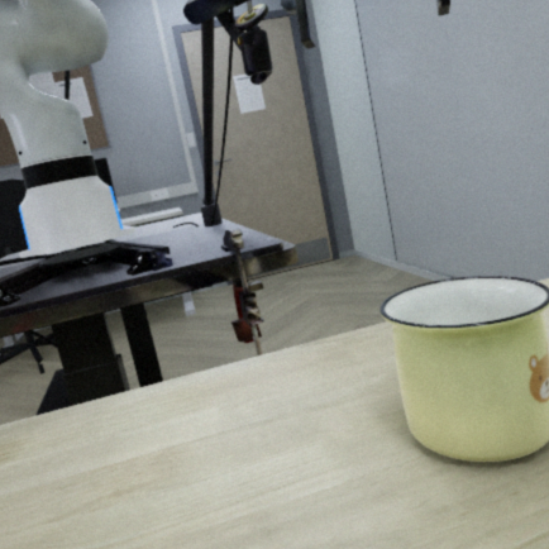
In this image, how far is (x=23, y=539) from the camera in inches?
12.09

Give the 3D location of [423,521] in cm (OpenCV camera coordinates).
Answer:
(7.3, 12.3, 26.1)

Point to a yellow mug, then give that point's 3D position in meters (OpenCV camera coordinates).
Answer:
(463, 390), at (0.102, 0.062, 0.281)

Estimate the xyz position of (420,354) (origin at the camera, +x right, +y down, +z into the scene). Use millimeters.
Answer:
(82, 45, 293)

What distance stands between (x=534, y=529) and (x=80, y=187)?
2.410 feet

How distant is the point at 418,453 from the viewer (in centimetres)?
31.7

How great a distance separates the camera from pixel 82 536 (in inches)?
11.77

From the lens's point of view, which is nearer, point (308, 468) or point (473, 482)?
point (473, 482)

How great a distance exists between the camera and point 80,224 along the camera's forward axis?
785mm

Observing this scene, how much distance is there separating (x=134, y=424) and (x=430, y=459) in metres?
0.243

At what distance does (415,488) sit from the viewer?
0.286 m

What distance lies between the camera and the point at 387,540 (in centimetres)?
25.3

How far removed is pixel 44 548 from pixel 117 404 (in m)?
0.189

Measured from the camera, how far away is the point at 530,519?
0.250 metres

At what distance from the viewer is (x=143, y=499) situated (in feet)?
1.064

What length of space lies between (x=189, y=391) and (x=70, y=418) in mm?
111

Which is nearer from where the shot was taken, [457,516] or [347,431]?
[457,516]

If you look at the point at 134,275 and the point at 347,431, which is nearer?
the point at 347,431
